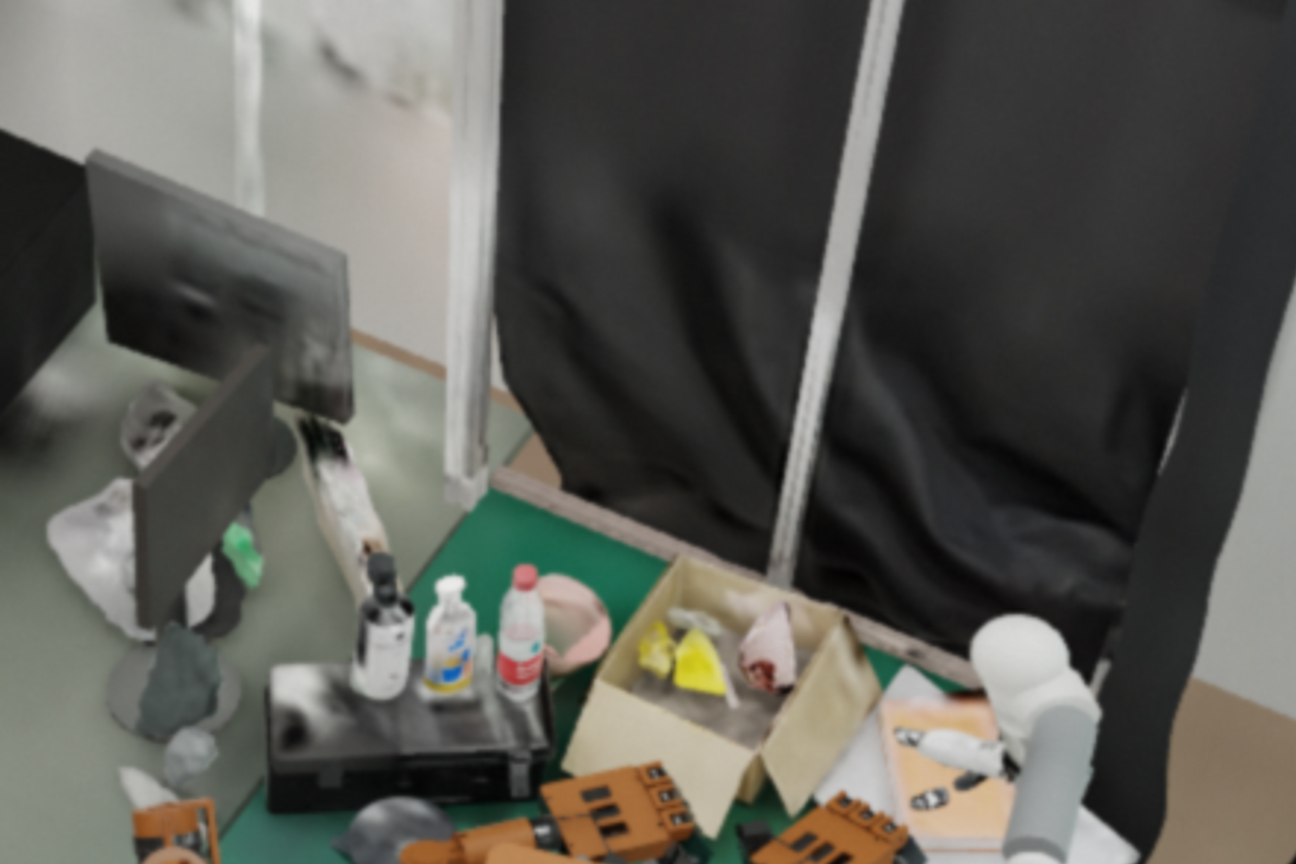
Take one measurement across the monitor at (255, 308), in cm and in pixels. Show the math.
Real size ≈ 38.8 cm
Edges: (94, 241), (352, 349)
Size in the image = √((352 - 94)² + (349 - 241)²) = 280 px
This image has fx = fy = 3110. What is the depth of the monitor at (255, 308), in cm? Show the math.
Depth = focal length × real size / size in the image = 3110 × 38.8 / 280 = 431.0 cm
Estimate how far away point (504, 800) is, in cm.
412.4
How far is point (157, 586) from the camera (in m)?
3.896
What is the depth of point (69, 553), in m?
4.285
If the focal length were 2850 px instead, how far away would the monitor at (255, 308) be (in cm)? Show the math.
Depth = focal length × real size / size in the image = 2850 × 38.8 / 280 = 394.9 cm
